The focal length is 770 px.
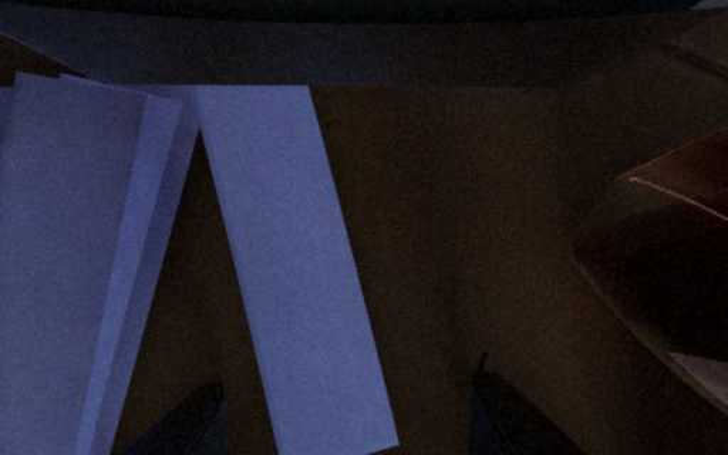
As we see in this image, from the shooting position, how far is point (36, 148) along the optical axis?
0.119 meters

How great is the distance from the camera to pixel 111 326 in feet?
0.390

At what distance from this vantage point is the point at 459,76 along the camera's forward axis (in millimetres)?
24

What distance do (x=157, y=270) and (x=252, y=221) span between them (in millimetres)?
17

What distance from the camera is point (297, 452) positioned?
0.119m

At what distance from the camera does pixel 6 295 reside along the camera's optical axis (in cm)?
11.7

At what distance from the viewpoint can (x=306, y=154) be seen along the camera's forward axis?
0.125 meters

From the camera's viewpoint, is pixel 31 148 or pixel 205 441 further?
pixel 31 148

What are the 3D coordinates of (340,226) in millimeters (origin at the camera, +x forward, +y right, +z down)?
(124, -4, 0)

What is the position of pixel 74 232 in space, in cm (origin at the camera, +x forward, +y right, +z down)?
(11.8, -4.4, 0.1)

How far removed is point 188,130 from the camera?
12.5 centimetres

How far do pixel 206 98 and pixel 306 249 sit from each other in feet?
0.095

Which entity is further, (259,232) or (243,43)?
(259,232)

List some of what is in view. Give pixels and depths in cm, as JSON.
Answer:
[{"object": "white paper strip", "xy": [319, 292], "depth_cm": 12.2}]

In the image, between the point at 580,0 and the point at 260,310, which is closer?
the point at 580,0

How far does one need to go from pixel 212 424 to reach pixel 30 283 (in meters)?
0.040

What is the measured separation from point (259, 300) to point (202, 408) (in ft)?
0.078

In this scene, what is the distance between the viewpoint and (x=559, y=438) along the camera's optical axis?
0.287 ft
